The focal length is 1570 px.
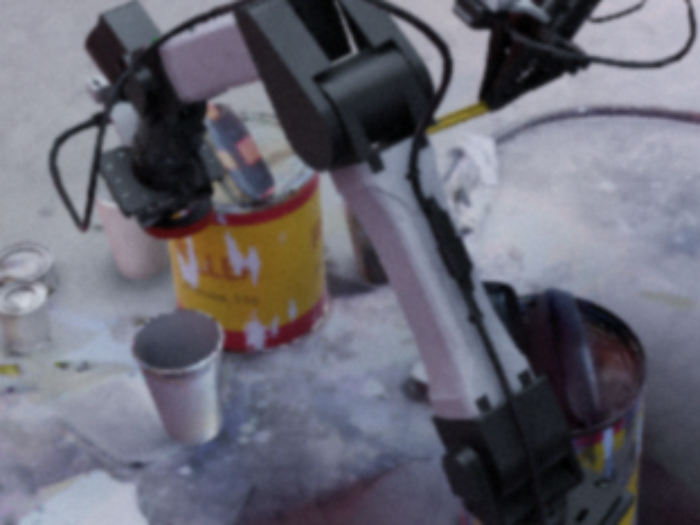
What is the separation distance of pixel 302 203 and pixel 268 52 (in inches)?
20.73

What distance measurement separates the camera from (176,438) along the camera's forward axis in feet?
5.163

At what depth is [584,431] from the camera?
1.297m

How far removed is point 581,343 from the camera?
53.20 inches

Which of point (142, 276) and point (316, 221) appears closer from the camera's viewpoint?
point (316, 221)

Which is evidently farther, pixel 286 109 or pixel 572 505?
pixel 572 505

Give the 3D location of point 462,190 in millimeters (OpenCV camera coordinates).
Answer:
(130, -83, 1814)

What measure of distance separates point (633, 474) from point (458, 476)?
1.084 feet

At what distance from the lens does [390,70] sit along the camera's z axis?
1067 mm

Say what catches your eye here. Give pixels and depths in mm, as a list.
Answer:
- small metal can [32,314]: 1668 mm
- cup [194,377]: 1503 mm

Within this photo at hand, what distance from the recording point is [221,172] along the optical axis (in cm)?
143.3

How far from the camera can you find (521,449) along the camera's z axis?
43.13 inches

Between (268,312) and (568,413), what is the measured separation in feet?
1.423

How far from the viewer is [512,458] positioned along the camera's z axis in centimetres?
109.2

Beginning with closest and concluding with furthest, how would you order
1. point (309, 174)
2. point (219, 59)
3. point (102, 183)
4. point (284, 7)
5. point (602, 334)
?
point (284, 7) → point (219, 59) → point (602, 334) → point (309, 174) → point (102, 183)

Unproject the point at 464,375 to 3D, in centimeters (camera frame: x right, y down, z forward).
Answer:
(7.9, 7.8, 108.5)

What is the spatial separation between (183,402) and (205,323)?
0.083 metres

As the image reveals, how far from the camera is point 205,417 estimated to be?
1.554m
